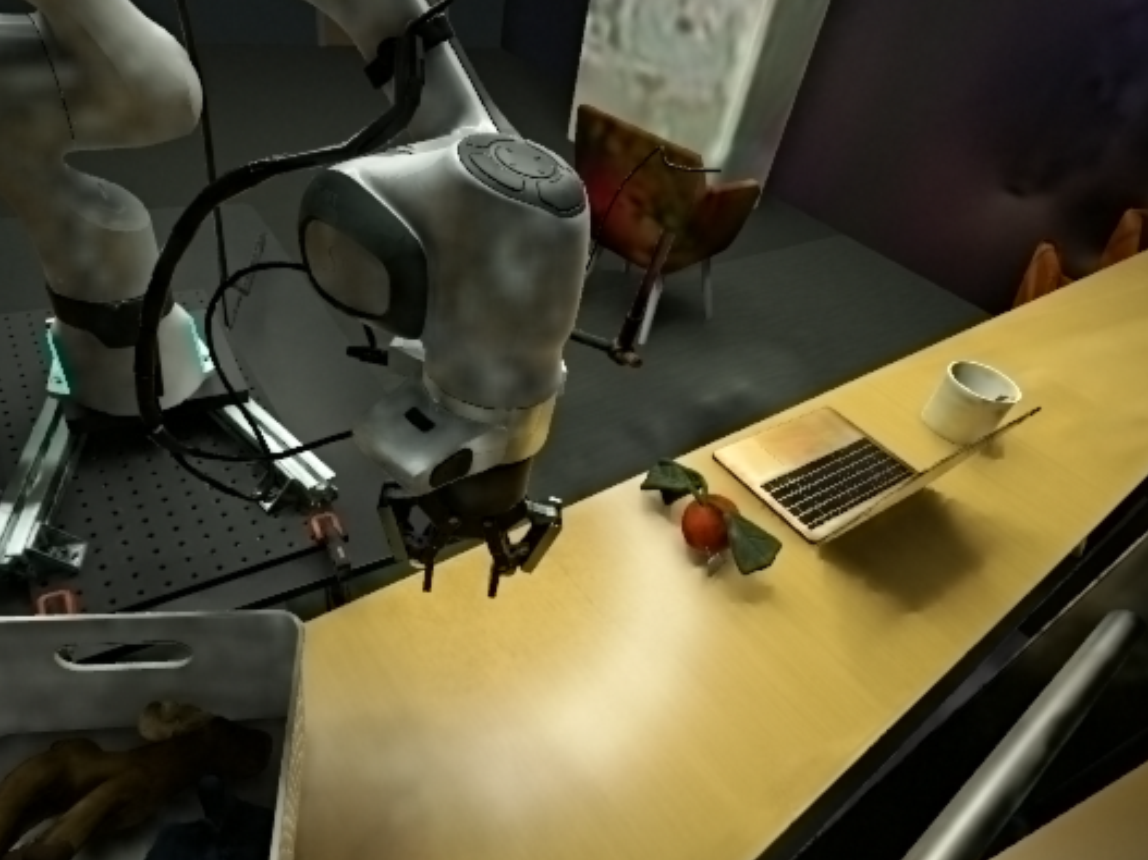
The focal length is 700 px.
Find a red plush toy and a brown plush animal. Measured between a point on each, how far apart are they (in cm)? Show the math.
Red plush toy: at (759, 551), depth ≈ 88.0 cm
Brown plush animal: at (53, 774), depth ≈ 54.9 cm
Gap in the image plane ≈ 65.4 cm
Depth gap = 88.0 − 54.9 = 33.1 cm
Straight-line distance = √(gap in the image plane² + depth gap²) = √(65.4² + 33.1²) = 73.3 cm
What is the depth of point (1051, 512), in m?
1.16
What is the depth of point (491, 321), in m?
0.38
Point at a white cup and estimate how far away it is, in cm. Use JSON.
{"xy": [950, 408], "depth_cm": 122.7}
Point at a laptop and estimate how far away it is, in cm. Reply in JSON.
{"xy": [780, 462], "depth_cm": 110.5}
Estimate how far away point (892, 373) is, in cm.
140.1
